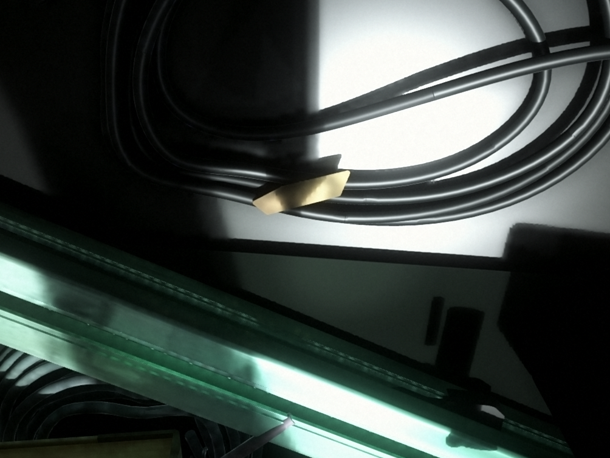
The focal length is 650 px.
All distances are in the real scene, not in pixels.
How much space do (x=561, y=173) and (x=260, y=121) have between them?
12.9cm

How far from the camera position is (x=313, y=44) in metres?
0.26

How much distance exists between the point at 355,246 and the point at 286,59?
88 millimetres

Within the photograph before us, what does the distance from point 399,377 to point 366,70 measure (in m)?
0.14

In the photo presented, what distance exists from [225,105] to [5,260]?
0.10 metres

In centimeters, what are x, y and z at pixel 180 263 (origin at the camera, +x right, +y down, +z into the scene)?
(-5.5, 1.5, 28.5)

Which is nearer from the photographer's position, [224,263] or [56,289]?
[56,289]

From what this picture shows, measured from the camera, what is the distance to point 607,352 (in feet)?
0.82

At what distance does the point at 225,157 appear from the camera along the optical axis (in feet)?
0.91

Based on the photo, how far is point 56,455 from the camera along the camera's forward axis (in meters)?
0.26

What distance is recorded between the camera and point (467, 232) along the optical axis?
0.29m

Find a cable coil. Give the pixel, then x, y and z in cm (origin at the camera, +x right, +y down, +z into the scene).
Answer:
(304, 187), at (0.0, -1.7, 26.7)

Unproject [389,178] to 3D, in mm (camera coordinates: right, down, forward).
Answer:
(36, -21, 274)

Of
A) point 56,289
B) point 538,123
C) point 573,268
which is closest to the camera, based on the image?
point 56,289

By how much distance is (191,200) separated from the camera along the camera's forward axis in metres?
0.28

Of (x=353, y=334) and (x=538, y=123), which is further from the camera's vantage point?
(x=353, y=334)

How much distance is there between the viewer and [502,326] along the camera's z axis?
29.7 cm

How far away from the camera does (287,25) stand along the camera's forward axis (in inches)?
10.15
